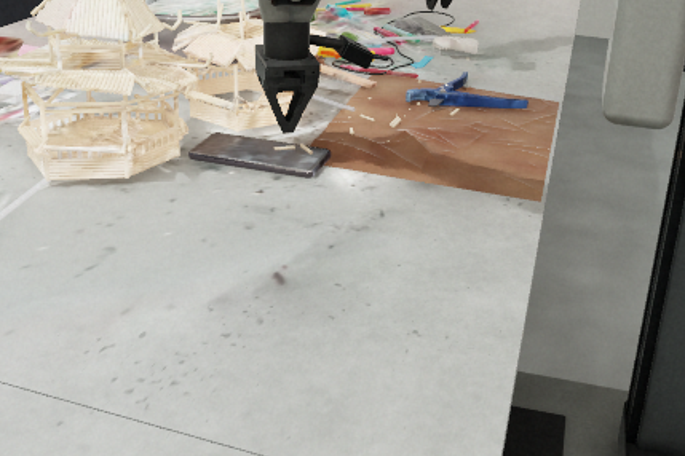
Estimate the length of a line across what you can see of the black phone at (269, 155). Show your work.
True size ≈ 17.3 cm
Edge pixels: (195, 145), (323, 164)
Size in the image = √((323 − 195)² + (164 − 145)²) = 129 px
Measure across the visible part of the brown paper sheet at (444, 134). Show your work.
True size ≈ 32.0 cm
Edge pixels: (337, 116), (550, 152)
Size in the image = √((550 − 337)² + (152 − 116)²) = 216 px
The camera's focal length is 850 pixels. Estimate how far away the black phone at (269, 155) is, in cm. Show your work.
Depth = focal length × true size ÷ size in the image = 850 × 17.3 ÷ 129 = 114.0 cm
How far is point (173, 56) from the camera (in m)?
1.092
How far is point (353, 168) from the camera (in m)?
1.089
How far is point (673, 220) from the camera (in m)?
1.181
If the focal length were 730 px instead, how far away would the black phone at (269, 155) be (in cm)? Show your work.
Depth = focal length × true size ÷ size in the image = 730 × 17.3 ÷ 129 = 97.9 cm
